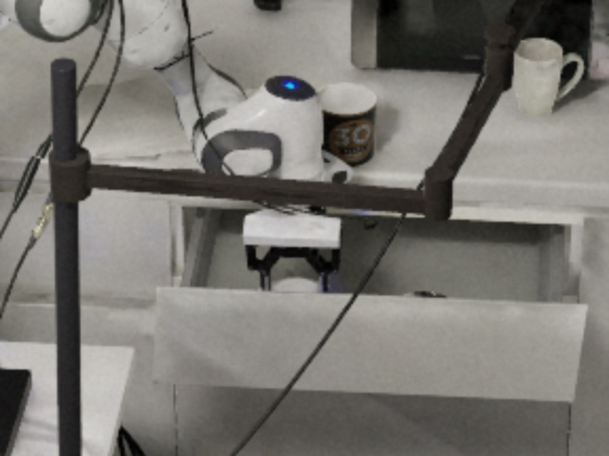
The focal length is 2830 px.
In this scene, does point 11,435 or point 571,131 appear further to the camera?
point 571,131

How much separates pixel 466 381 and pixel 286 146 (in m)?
0.425

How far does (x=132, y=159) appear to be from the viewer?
160.44 inches

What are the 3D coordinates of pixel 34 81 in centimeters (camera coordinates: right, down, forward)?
(-40.5, -22.1, 425.8)

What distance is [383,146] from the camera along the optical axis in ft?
13.465

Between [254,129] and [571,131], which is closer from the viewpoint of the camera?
[254,129]

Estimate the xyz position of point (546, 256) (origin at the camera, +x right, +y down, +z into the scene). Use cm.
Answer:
(35.8, 4.2, 417.7)

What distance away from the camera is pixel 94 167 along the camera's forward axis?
323.5 centimetres

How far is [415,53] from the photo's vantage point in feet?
13.899

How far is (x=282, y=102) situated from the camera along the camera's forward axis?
12.510ft

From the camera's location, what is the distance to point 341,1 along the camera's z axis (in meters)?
4.465

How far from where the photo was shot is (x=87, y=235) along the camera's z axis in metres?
4.149

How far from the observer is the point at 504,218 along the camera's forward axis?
13.437 feet

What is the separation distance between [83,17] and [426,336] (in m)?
0.707

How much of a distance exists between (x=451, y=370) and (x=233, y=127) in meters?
0.468

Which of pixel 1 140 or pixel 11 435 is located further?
pixel 1 140

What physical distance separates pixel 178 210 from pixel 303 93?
39.3cm
